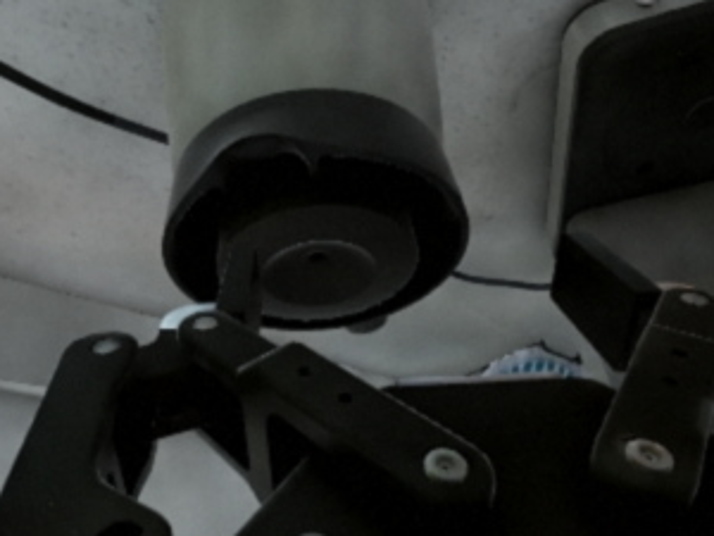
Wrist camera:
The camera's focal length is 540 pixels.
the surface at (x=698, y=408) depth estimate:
3 in
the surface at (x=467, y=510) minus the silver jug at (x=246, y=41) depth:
-6 in
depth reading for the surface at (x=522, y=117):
17 in
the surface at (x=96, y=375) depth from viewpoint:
4 in
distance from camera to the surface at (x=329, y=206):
8 in
